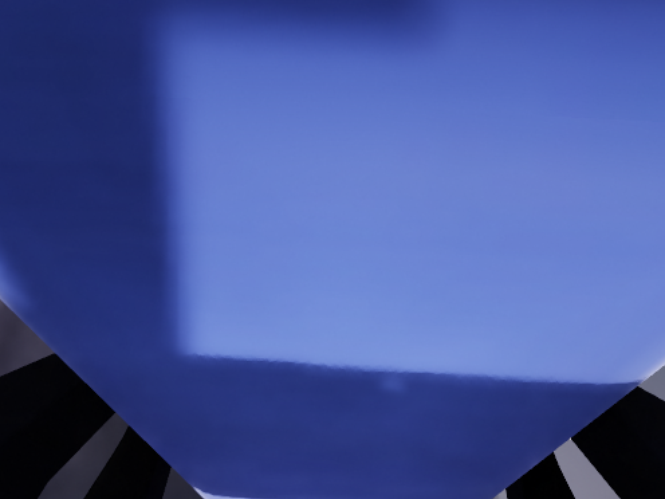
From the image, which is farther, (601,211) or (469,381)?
(469,381)

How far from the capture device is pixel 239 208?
3.2 cm

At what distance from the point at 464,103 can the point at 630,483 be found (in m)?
0.06

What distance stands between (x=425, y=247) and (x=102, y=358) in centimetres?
3.7

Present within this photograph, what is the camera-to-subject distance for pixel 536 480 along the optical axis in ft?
0.30

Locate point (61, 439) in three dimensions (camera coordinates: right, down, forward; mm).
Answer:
(-35, 24, 63)

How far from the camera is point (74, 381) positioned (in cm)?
6.7

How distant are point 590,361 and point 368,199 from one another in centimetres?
2.9

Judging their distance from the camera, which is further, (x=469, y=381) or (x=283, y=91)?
(x=469, y=381)

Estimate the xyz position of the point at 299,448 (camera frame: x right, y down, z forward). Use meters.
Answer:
(-0.005, 0.030, 0.074)

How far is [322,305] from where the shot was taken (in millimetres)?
40

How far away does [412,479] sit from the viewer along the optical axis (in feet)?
0.28

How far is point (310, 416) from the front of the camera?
6.2 cm

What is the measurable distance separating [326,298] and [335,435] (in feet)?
0.12

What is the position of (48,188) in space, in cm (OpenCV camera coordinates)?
(-1.8, -0.4, 3.2)

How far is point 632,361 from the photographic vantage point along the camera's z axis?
4.4cm

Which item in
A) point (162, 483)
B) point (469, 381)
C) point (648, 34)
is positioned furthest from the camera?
point (162, 483)

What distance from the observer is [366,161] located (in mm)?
29

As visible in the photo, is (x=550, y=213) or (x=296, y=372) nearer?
(x=550, y=213)

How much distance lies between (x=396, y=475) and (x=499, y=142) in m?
0.07

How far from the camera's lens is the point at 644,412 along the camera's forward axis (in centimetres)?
6.5

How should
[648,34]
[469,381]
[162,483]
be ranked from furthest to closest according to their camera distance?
[162,483] > [469,381] > [648,34]
